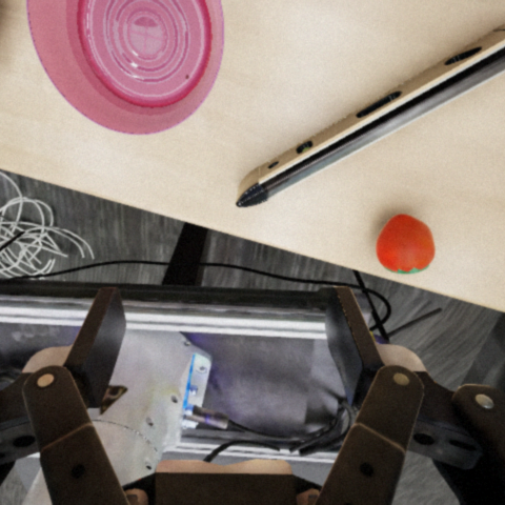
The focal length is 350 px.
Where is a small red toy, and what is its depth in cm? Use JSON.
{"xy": [405, 240], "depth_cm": 27.3}
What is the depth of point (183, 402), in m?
0.42
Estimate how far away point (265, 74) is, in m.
0.26
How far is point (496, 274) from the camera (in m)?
0.33
